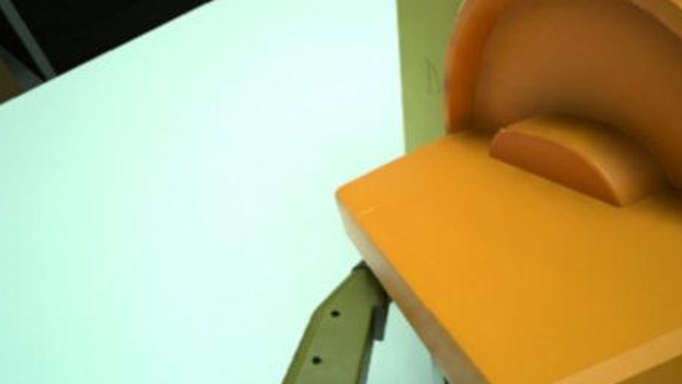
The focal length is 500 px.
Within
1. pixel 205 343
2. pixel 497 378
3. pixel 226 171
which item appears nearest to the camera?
pixel 497 378

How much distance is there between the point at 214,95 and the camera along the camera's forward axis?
0.442 metres

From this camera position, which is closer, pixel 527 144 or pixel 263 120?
pixel 527 144

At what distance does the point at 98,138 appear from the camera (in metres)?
0.420

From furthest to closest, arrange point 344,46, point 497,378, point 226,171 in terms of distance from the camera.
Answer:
1. point 344,46
2. point 226,171
3. point 497,378

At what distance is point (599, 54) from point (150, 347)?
27.2 centimetres

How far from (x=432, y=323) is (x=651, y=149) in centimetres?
4.0

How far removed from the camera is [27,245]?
0.345m

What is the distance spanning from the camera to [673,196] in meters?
0.065

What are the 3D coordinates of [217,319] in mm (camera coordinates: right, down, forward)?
(-69, 72, 285)

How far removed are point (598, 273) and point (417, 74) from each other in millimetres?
115

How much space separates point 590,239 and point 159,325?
0.888 feet

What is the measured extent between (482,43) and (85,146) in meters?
0.395

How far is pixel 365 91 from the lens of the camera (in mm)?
418

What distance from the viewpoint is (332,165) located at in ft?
1.180

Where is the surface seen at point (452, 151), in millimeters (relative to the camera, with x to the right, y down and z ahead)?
(25, -9, 109)

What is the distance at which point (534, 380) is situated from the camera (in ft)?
0.152

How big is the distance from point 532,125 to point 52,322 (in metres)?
0.307

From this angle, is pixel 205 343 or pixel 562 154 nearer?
pixel 562 154

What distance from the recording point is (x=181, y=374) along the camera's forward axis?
26.5 cm

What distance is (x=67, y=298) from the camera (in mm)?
309

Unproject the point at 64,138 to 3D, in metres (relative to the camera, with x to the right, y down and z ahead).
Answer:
(-0.232, -0.045, 0.426)

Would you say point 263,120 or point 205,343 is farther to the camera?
point 263,120
